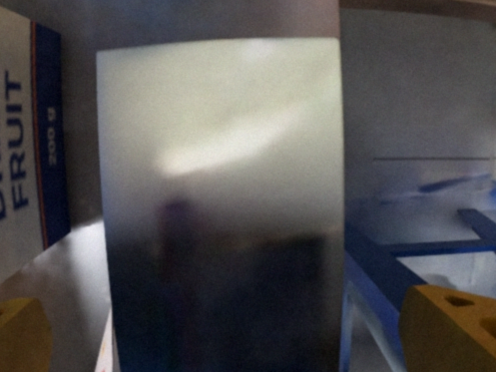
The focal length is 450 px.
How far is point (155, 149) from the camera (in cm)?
8.4
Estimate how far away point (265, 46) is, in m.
0.079
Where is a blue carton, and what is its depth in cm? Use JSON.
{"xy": [219, 325], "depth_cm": 9.2}
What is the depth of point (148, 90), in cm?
8.1
